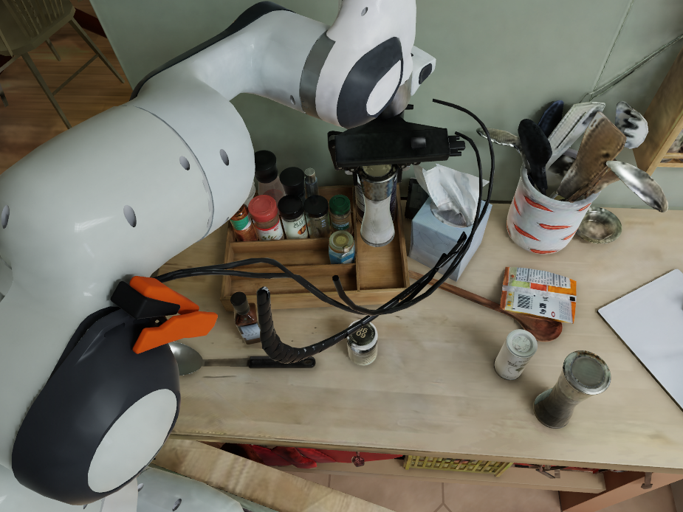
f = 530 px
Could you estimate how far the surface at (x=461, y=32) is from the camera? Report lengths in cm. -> The surface at (x=461, y=32) has a depth from the camera of 82.4 cm.
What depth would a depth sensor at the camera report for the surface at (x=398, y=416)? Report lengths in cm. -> The estimated depth of the surface at (x=398, y=416) from the camera is 92.5 cm.
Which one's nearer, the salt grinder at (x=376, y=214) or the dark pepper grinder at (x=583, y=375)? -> Of the dark pepper grinder at (x=583, y=375) and the salt grinder at (x=376, y=214), the one nearer the lens is the dark pepper grinder.
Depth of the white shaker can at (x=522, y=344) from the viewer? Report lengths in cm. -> The white shaker can at (x=522, y=344) appears at a camera distance of 86.7 cm.
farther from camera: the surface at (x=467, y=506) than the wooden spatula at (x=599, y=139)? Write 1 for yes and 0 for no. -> 1
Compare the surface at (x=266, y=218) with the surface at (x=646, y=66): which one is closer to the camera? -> Looking at the surface at (x=266, y=218) and the surface at (x=646, y=66), what sits nearer the lens is the surface at (x=646, y=66).
